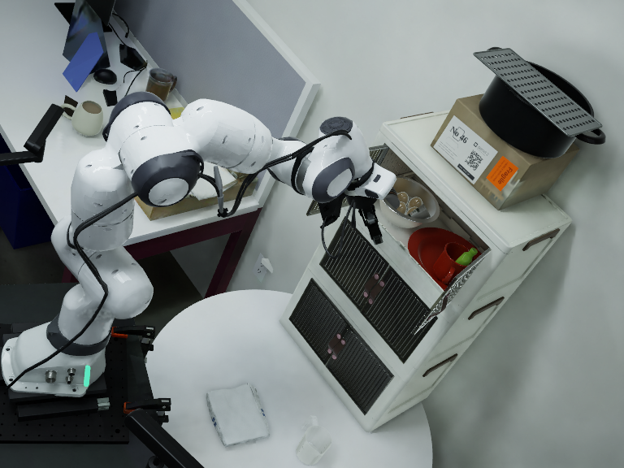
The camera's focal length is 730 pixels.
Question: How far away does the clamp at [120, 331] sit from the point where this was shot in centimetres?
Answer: about 182 cm

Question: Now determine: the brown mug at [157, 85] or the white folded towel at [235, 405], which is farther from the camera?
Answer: the brown mug

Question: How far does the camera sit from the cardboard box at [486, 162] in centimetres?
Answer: about 176 cm

